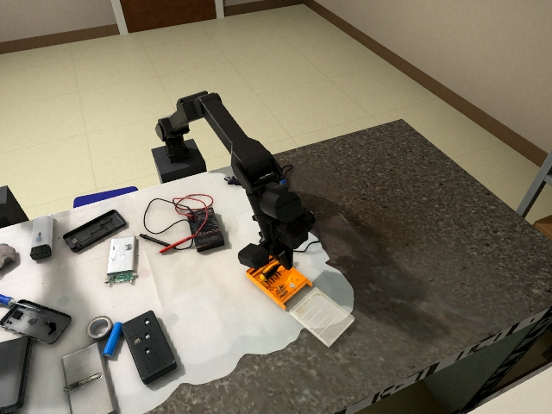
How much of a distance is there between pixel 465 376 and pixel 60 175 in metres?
2.284

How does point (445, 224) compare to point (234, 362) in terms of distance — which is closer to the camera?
point (234, 362)

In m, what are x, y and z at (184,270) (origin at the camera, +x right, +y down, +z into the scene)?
(-0.217, 0.150, 0.952)

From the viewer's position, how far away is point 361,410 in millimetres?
1430

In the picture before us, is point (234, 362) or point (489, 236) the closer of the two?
point (234, 362)

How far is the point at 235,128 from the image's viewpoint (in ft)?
2.664

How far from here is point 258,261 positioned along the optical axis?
2.593 ft

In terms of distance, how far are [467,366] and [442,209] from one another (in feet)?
1.691

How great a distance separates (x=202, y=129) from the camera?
270.1 centimetres

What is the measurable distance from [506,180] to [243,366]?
82.56 inches

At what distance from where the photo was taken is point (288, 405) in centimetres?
73.4

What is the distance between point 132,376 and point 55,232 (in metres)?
0.475

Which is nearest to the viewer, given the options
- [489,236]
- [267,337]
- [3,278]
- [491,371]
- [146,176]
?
[267,337]

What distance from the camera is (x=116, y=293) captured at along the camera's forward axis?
90.8cm

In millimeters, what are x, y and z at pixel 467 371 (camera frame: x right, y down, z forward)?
(584, 502, 1234)

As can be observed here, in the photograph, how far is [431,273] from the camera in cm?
93.7

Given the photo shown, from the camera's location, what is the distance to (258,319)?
858 millimetres
